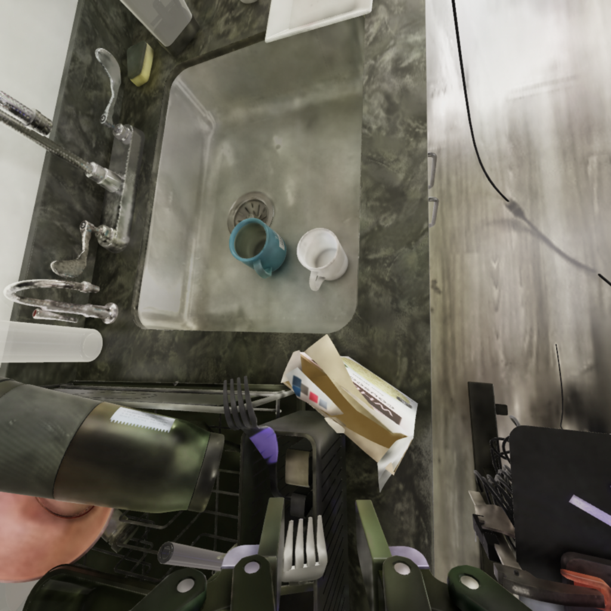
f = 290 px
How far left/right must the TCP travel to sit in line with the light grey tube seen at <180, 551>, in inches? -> 2.9 in to the left
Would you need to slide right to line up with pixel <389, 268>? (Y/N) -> Y
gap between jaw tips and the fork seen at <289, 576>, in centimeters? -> 8.6 cm
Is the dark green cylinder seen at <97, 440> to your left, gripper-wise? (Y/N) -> Y
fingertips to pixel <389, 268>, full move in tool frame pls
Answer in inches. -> 3.9 in to the right / 6.7 in up / 8.8 in forward
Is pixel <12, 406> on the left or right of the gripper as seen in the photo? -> left
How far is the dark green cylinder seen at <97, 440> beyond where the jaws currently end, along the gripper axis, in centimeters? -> 8.7 cm
